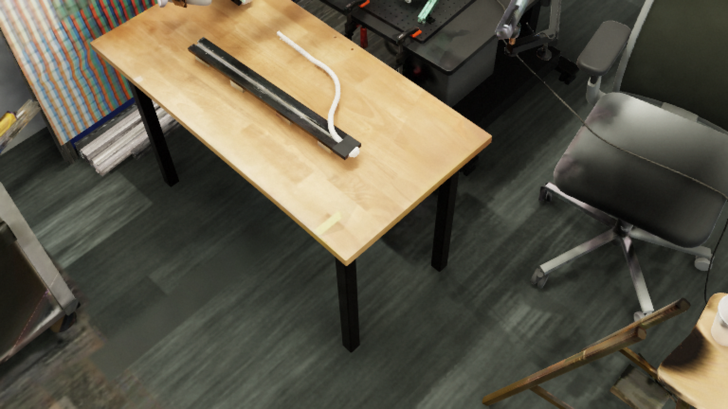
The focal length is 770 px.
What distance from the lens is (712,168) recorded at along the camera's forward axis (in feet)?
7.789

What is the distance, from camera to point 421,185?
2.154 m

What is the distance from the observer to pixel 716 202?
2.299 meters

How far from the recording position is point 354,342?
2.602 meters

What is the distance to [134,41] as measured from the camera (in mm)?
2526

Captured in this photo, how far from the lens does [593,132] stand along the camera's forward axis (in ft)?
7.978

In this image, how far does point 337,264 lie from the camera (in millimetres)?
2224

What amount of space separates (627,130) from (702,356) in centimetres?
87.6

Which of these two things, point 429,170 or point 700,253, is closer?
point 429,170

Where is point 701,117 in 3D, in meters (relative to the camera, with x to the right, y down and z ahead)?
(1.120, -0.287, 2.557)

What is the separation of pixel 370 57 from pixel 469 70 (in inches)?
13.96

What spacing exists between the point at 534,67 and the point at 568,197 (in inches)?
25.41

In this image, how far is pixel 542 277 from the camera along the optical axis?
2747 mm

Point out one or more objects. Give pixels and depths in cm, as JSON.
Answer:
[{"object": "stool", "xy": [699, 351], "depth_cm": 184.4}, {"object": "black grooved bar", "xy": [239, 76], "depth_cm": 233.9}, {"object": "white rope", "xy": [335, 135], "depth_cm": 217.7}]

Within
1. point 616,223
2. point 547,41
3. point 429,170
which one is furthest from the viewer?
point 616,223

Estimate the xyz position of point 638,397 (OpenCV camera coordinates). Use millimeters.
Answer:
(902, 634, 2535)

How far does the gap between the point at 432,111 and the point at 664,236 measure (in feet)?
2.543

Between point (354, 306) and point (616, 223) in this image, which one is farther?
point (616, 223)
